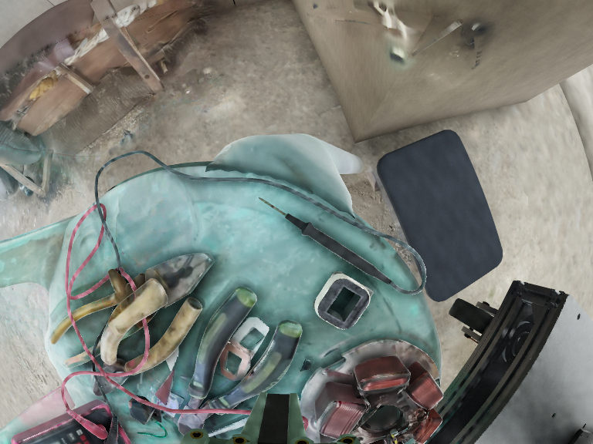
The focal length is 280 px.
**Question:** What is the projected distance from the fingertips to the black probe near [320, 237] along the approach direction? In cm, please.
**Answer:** 3.0 centimetres

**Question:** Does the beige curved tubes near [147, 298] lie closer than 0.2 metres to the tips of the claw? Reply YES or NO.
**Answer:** YES

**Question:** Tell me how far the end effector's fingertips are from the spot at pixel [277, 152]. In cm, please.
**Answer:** 18.7 centimetres

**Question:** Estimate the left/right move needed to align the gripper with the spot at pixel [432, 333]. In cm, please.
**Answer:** 12.0 centimetres right

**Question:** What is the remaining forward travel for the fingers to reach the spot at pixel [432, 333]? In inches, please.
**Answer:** 1.8 inches

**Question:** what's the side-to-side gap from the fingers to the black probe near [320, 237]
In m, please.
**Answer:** 0.027 metres right

